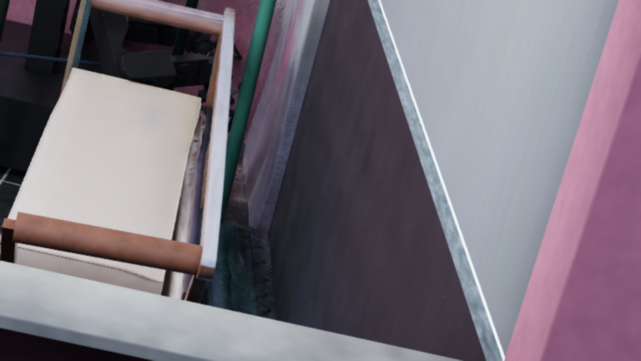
<question>Do you think pixel (64, 169) or the long green pole at (239, 125) is closer to the camera?</question>
<answer>Pixel (64, 169).</answer>
<question>How far away from the viewer does pixel (407, 126) sit? Round it.</question>
<answer>11 ft.</answer>
<question>Pixel (116, 180) — depth? Round it.</question>
<answer>12 ft.</answer>
<question>Pixel (30, 231) and pixel (13, 195): which is further from the camera?</question>
<answer>Pixel (13, 195).</answer>
